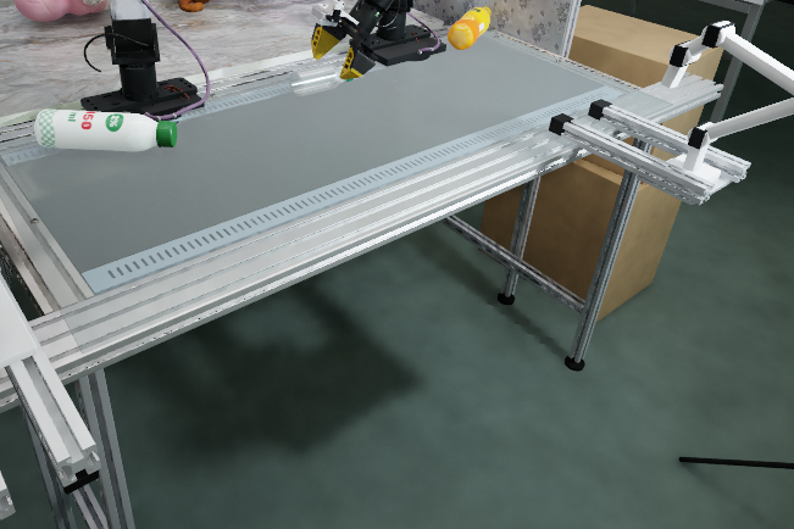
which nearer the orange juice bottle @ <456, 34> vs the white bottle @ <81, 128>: the white bottle
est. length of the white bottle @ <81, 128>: 19 centimeters
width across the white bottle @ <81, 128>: 6 centimeters
